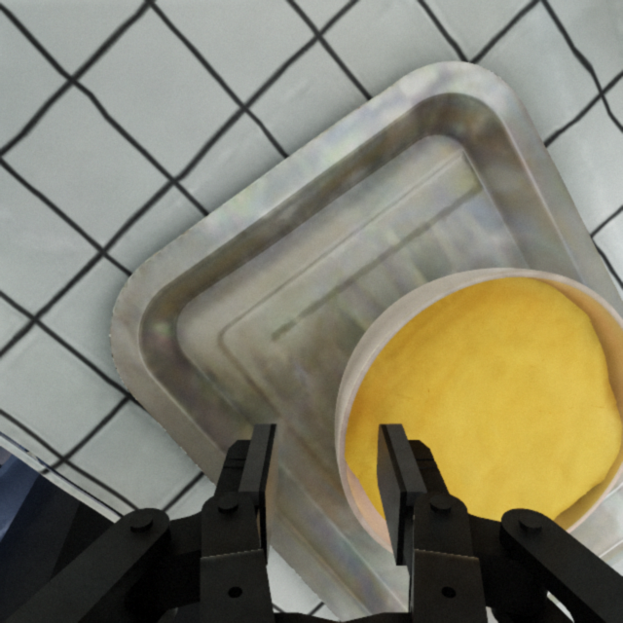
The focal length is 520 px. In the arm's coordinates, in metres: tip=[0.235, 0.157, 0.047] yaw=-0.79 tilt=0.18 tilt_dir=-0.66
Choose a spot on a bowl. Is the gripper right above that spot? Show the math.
Bowl: pixel (438, 289)
Spot straight below the gripper: (296, 379)
Offset right in the image ~ 0.039 m
Offset up in the image ~ 0.049 m
Image right, in the arm's axes = (cos(yaw), sin(yaw)) = (cos(-0.79), sin(-0.79)) = (0.704, -0.710)
Image up, in the arm's axes = (-sin(yaw), cos(yaw)) = (0.710, 0.704)
Move = offset right * image right + offset up * image up = 0.039 * (0.704, -0.710) + 0.049 * (0.710, 0.704) = (0.062, 0.007) m
Target = tip + move = (0.235, 0.157) + (0.062, 0.007) = (0.297, 0.164) m
Distance to move = sqrt(0.062**2 + 0.007**2) = 0.062 m
Lined up (within 0.02 m)? 0.062 >= 0.02, so no
